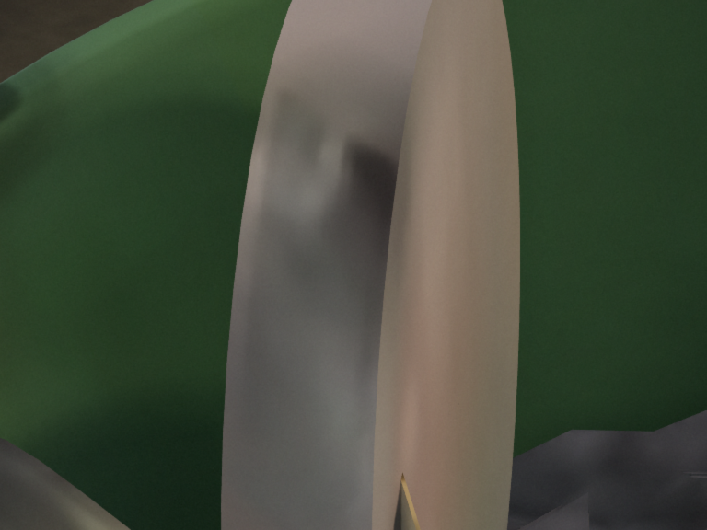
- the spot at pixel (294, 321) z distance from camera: 44.8 cm.
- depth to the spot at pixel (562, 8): 65.0 cm.
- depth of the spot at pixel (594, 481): 66.6 cm.
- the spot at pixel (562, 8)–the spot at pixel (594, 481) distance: 12.9 cm.
